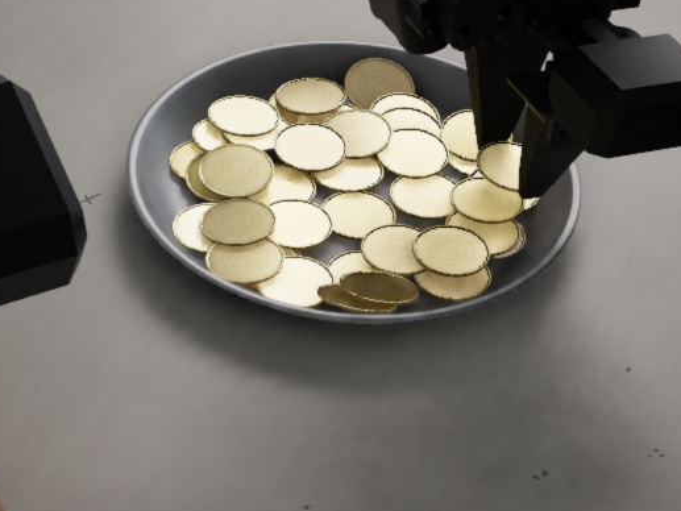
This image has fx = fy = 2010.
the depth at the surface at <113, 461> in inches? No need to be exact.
30

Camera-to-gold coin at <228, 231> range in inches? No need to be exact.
34

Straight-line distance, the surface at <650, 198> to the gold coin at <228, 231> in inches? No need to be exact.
8

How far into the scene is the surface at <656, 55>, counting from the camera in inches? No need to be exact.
31

